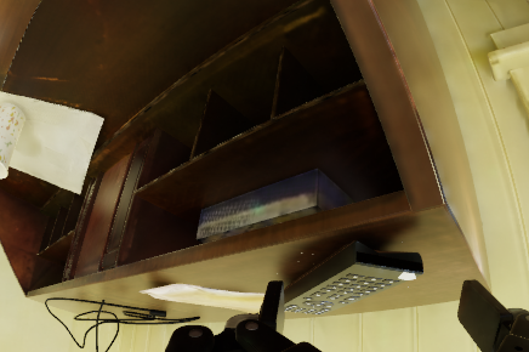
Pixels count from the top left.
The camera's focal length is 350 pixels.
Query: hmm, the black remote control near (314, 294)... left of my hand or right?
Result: left
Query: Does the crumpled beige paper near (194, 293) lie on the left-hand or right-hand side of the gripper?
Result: left
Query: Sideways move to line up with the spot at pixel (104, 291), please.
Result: 337 millimetres left
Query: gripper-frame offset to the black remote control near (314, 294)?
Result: 28 millimetres left, then 44 millimetres down, then 80 millimetres forward
